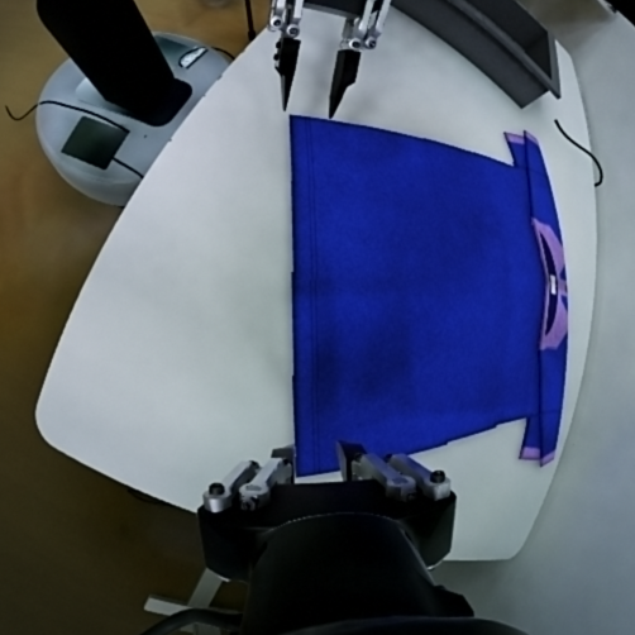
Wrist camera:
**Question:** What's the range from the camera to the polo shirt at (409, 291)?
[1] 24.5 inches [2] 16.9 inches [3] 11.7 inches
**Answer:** 3

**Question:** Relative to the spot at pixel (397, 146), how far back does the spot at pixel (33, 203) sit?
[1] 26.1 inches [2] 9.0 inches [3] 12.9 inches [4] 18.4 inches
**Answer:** 4

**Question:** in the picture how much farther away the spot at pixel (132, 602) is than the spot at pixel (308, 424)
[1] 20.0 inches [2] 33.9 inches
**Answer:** 1

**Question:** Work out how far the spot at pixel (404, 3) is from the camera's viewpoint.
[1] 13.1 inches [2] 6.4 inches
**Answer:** 1

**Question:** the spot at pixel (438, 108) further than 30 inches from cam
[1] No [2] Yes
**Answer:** 1

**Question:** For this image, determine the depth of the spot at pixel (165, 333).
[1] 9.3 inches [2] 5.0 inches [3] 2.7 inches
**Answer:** 1

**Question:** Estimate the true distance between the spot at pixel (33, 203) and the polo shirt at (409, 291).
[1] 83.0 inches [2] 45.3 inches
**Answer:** 2

